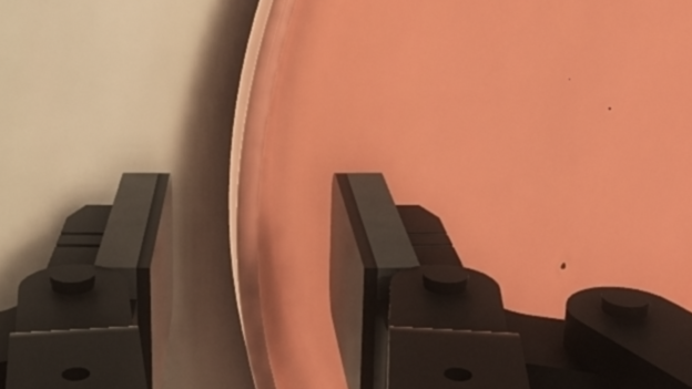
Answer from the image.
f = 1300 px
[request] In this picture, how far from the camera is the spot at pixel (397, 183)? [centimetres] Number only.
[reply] 23.7
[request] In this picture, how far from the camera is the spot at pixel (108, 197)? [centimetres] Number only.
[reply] 20.6
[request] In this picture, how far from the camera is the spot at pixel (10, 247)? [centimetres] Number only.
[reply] 19.8
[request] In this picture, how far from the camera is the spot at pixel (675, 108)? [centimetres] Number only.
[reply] 27.8
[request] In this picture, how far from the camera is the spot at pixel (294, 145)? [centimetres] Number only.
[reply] 21.9
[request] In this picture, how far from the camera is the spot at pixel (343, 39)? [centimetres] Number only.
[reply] 22.0
